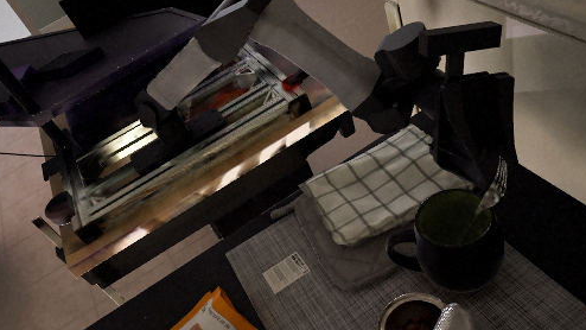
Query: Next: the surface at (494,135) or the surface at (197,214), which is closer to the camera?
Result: The surface at (494,135)
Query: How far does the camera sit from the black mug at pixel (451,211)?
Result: 65.8cm
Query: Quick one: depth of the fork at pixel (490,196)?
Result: 58.6cm
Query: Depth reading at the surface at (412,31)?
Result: 64.8cm
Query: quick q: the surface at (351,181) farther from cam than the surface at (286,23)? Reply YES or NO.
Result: YES
